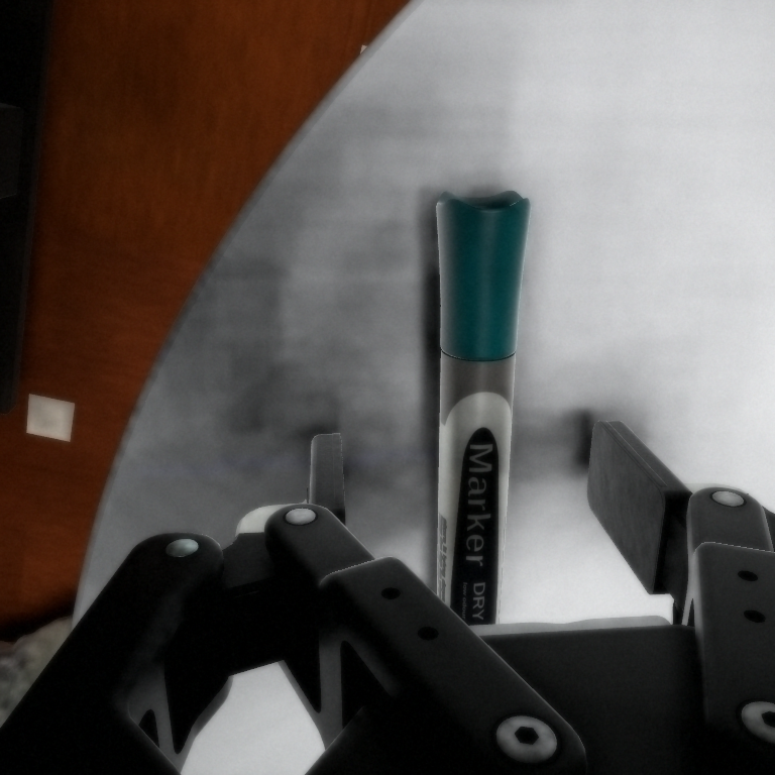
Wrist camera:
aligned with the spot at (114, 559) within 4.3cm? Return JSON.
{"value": false}
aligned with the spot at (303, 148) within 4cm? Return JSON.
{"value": false}
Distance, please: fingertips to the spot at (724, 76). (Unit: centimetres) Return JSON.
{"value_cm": 9.8}
